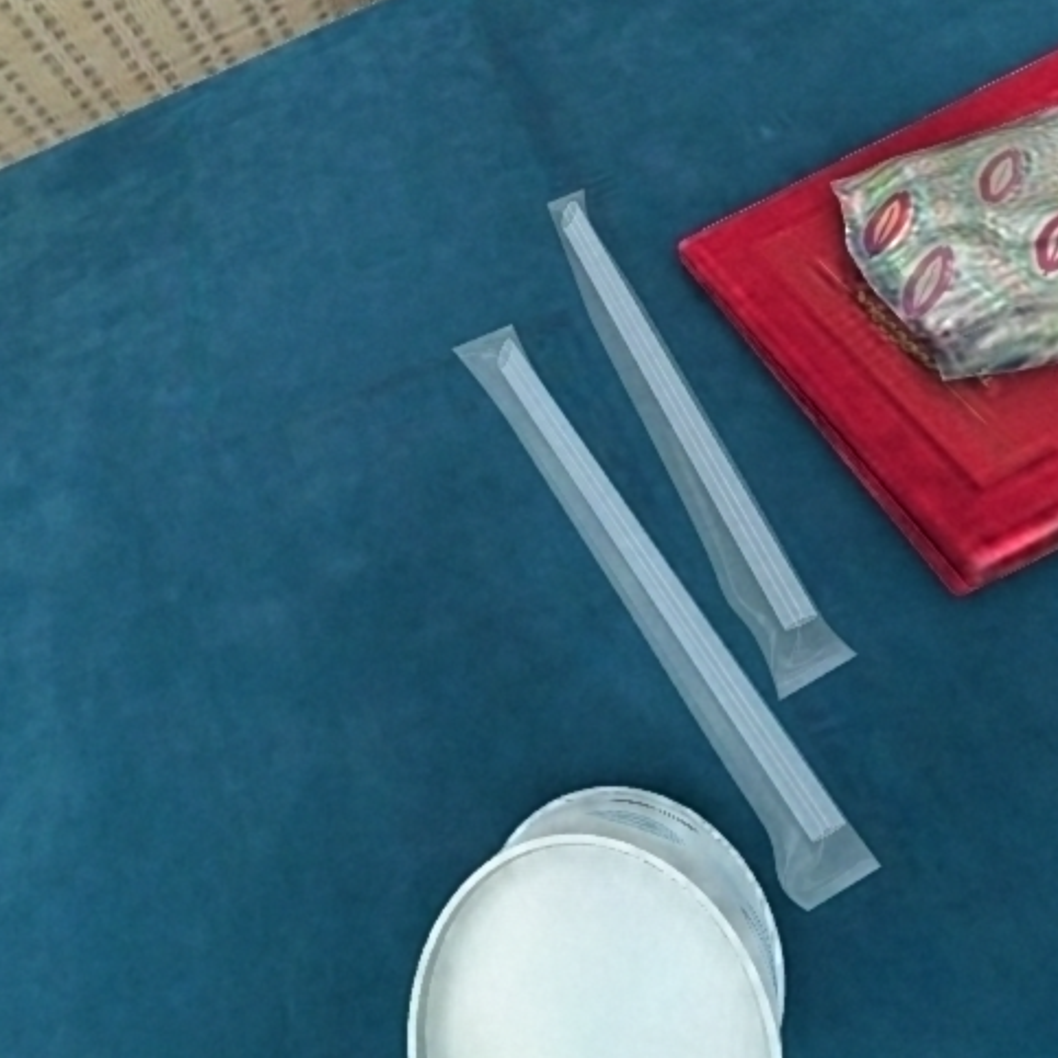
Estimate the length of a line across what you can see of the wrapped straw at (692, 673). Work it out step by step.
Physical size ~ 21.0 cm
Endpoints: (466, 342), (840, 890)
Size in pixels = sqrt((840 - 466)**2 + (890 - 342)**2) = 663 px
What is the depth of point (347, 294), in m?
0.31
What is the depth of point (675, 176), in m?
0.30
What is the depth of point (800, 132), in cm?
29.1
